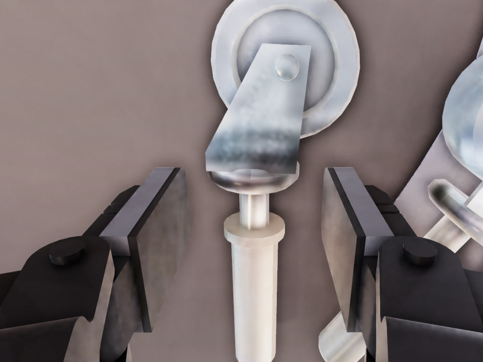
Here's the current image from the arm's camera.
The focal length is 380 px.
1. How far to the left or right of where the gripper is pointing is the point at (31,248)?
left: 7.8 cm
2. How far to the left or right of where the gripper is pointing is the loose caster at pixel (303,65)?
right: 1.2 cm
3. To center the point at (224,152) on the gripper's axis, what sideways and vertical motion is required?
left: 0.8 cm; up: 1.4 cm
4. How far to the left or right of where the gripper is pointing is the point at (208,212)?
left: 1.7 cm
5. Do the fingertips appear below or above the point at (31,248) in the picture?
above
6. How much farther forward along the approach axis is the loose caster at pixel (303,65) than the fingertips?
0.8 cm
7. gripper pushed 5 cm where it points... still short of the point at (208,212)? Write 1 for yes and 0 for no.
0
